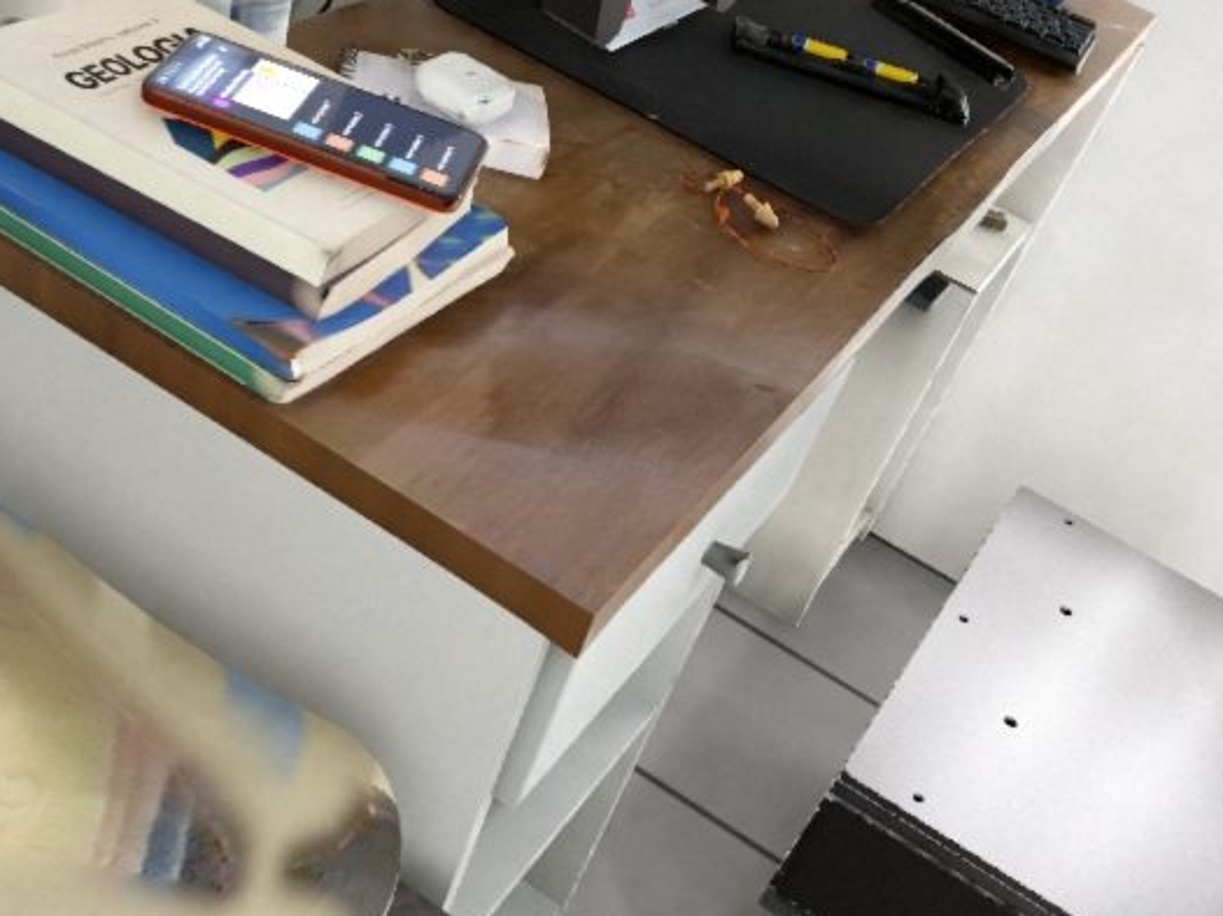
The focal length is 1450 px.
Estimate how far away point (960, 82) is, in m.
1.24
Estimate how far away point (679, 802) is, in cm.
160.5
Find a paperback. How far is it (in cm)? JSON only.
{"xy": [243, 264], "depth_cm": 71.1}
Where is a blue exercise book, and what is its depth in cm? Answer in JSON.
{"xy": [304, 346], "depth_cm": 69.1}
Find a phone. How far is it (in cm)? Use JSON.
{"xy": [315, 124], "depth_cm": 74.1}
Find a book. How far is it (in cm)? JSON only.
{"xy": [52, 252], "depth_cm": 72.7}
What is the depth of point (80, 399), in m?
0.77
